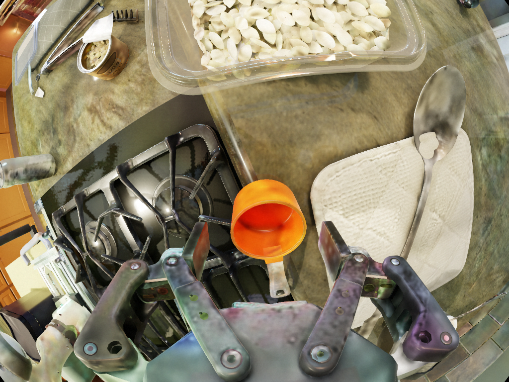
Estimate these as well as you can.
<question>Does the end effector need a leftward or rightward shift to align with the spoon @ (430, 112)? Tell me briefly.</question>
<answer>Confirmed: right.</answer>
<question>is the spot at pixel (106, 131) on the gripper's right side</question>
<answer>no</answer>
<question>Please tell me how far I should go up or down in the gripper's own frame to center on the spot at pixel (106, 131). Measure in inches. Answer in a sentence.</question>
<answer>The gripper's vertical error to the spot at pixel (106, 131), expressed in its own frame, is 2.3 inches up.</answer>
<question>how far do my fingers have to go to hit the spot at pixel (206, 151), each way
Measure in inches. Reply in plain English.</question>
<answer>To get to the spot at pixel (206, 151): 3.3 inches to the left, 0.4 inches up and 8.2 inches forward.</answer>
